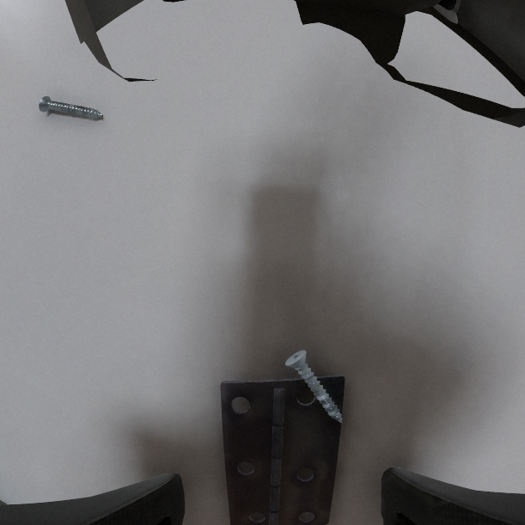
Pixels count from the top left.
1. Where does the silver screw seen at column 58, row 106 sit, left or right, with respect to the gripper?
Left
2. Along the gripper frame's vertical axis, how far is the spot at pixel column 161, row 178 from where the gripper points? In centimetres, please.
Up 9.3 cm
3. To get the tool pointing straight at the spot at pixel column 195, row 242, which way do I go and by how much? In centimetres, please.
Left 2.5 cm; up 7.3 cm
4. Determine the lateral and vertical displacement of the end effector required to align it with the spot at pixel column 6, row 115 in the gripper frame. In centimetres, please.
Left 12.3 cm; up 13.6 cm
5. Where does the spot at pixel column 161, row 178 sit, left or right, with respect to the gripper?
Left
